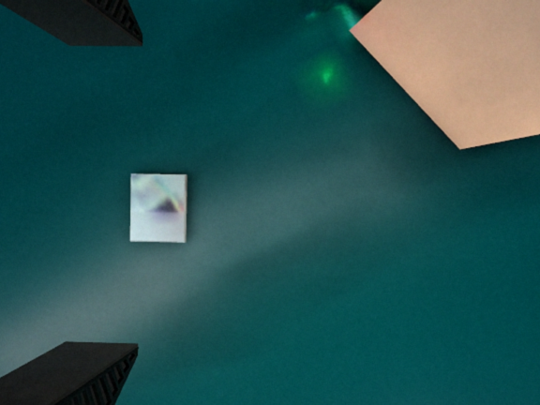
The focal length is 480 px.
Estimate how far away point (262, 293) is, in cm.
24.2
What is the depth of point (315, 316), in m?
0.24
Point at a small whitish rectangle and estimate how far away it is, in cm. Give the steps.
Position in the image: (158, 208)
Endpoints: (157, 241), (159, 174)
Size in the image = √((159 - 157)² + (241 - 174)²) = 67 px
True size ≈ 3.4 cm
Distance from the camera = focal length × true size / size in the image = 480 × 3.4 / 67 = 24.4 cm
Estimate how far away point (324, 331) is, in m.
0.24
